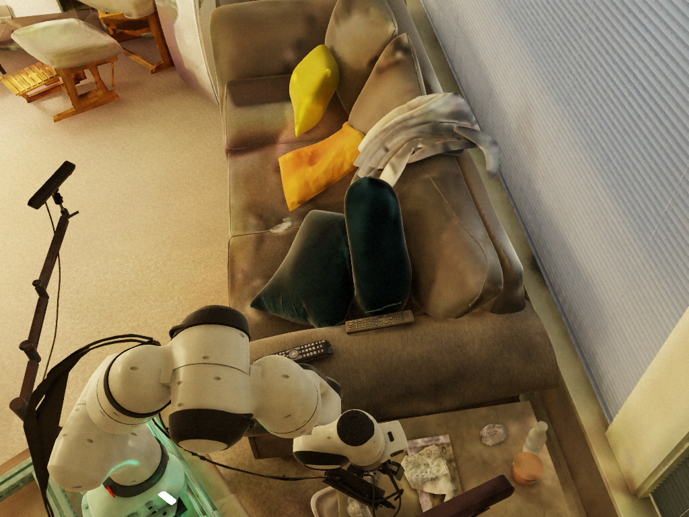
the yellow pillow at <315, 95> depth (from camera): 2.43 m.
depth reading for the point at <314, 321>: 1.76 m.
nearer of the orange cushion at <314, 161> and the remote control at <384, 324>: The remote control.
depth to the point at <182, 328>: 0.90 m.
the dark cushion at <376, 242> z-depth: 1.70 m.
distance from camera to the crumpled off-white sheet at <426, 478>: 1.50 m.
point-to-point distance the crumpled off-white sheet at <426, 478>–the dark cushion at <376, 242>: 0.64 m.
